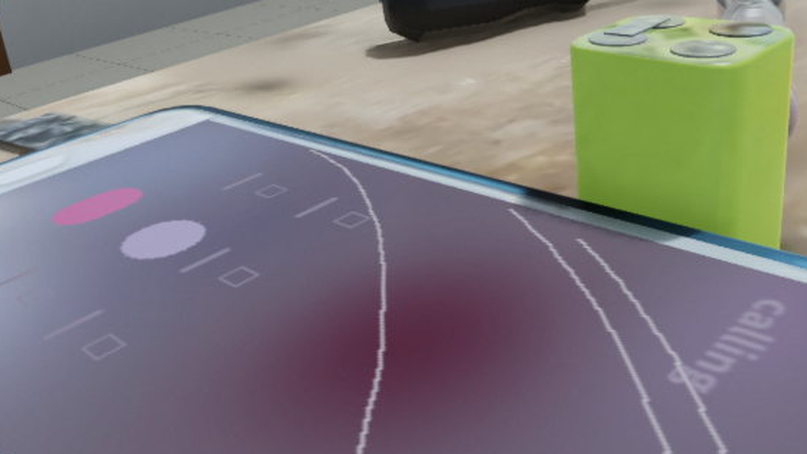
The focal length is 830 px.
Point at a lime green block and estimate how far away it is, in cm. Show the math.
Location: (669, 82)
Edge pixels: (573, 121), (787, 136)
Size in pixels = √((787 − 573)² + (136 − 121)²) = 215 px
Actual size ≈ 2.7 cm
Depth = focal length × actual size ÷ size in pixels = 830 × 2.7 ÷ 215 = 10.4 cm
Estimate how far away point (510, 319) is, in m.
0.089
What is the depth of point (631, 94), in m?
0.105
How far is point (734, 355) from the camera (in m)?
0.078
